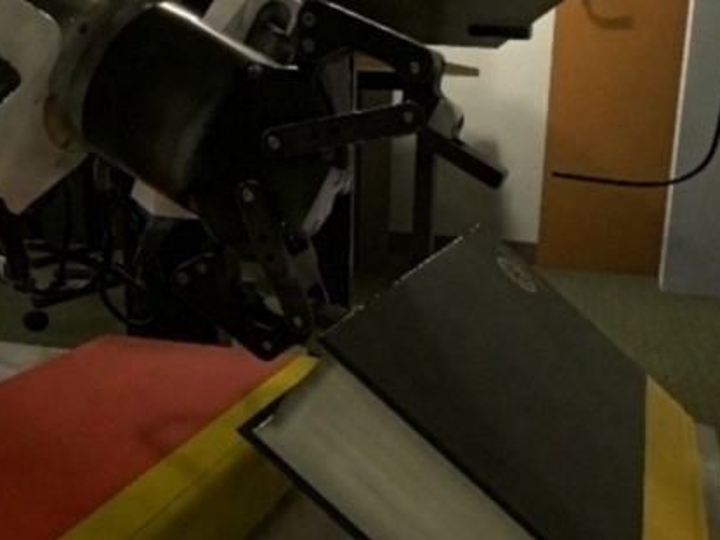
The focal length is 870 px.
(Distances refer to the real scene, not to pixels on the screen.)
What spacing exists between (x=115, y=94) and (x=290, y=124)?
0.227ft

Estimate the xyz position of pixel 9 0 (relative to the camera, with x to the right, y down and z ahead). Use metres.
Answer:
(-0.135, -0.104, 0.357)

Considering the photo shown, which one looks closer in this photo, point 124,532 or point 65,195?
point 124,532

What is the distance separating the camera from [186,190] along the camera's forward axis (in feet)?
1.271

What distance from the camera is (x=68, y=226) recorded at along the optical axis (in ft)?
2.332

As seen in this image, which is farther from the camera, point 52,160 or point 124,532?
point 52,160

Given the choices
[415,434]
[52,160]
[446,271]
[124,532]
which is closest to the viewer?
[415,434]

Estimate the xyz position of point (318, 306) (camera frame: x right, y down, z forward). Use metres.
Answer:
(-0.018, 0.016, 0.390)

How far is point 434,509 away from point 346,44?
0.191m

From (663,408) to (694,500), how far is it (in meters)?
0.080

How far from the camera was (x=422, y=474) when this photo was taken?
0.824 ft

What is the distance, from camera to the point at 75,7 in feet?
1.172

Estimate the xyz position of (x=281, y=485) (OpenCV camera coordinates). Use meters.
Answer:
(-0.038, 0.105, 0.422)

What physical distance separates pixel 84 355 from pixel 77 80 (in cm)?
20.0

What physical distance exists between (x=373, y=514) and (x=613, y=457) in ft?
0.368

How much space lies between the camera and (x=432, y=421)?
251mm

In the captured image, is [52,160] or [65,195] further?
[65,195]

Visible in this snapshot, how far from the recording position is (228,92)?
0.363 metres

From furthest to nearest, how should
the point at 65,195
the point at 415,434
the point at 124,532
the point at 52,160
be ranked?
the point at 65,195 > the point at 52,160 > the point at 124,532 > the point at 415,434

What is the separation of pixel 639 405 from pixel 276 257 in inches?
7.24

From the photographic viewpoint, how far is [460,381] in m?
0.286

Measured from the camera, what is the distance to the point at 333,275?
5.587 ft

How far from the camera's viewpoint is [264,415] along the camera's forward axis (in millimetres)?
278
